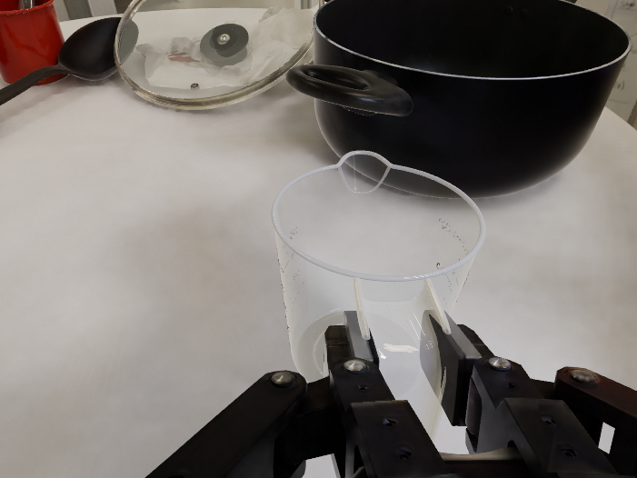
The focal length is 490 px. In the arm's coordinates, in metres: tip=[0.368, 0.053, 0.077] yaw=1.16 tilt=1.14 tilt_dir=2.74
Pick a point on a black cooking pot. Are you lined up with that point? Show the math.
Black cooking pot: at (423, 87)
Spot straight below the gripper: (369, 465)
Offset right in the picture ≈ 0.053 m
Offset up in the picture ≈ 0.207 m
Picture right, in the arm's axes = (cos(yaw), sin(yaw)) = (cos(1.16), sin(1.16)) = (0.399, 0.917)
Picture up, in the arm's axes = (-sin(yaw), cos(yaw)) = (-0.917, 0.399)
Move = offset right × picture right + offset up × picture up = 0.053 × (0.399, 0.917) + 0.207 × (-0.917, 0.399) = (-0.169, 0.131) m
New position = tip + move = (0.368, 0.053) + (-0.169, 0.131) = (0.199, 0.184) m
Length of the move = √((-0.169)² + 0.131²) = 0.214 m
Lined up (within 0.02 m)? 0.214 ≥ 0.02, so no
